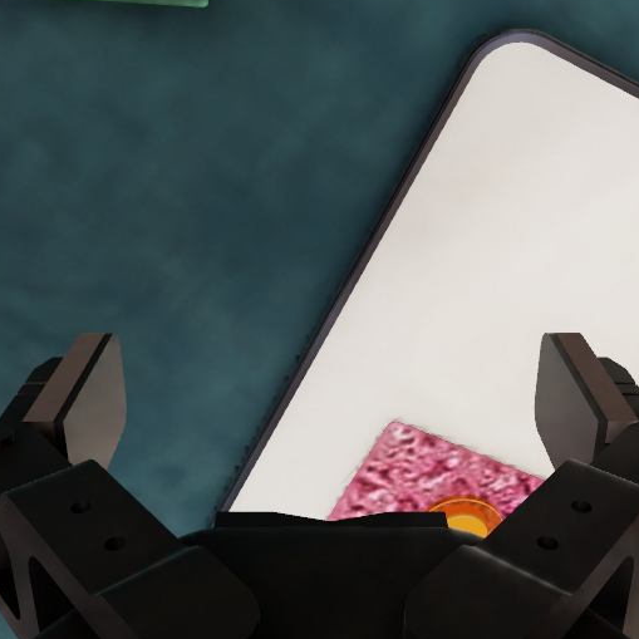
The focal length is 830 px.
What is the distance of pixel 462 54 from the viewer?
223 mm

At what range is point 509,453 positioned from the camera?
0.283 m

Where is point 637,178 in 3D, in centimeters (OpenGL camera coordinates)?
(9.0, 4.0, -23.3)

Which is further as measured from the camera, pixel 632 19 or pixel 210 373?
pixel 210 373

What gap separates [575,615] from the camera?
91mm

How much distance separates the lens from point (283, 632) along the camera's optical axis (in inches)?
3.63

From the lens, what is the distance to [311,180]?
0.793ft

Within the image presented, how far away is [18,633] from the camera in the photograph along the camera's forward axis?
12.1cm

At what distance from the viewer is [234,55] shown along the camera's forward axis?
0.224 m

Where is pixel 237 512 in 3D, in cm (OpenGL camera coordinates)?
(-1.1, -2.6, -11.3)

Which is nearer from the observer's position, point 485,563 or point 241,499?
point 485,563

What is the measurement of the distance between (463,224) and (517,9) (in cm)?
6.0

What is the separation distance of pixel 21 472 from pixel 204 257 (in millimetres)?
142

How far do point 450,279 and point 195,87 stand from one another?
9.3cm

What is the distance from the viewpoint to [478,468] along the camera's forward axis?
28.4cm

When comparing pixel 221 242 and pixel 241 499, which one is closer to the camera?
pixel 221 242

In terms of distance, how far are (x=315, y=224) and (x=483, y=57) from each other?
0.068 meters

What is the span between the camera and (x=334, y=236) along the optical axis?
0.251 metres

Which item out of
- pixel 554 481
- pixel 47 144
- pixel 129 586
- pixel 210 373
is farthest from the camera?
pixel 210 373

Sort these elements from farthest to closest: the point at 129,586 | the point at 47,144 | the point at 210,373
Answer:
the point at 210,373 > the point at 47,144 > the point at 129,586

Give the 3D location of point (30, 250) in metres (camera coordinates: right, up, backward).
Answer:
(-0.088, 0.021, -0.255)

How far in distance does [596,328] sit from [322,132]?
10.5cm

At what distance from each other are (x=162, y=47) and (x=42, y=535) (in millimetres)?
160
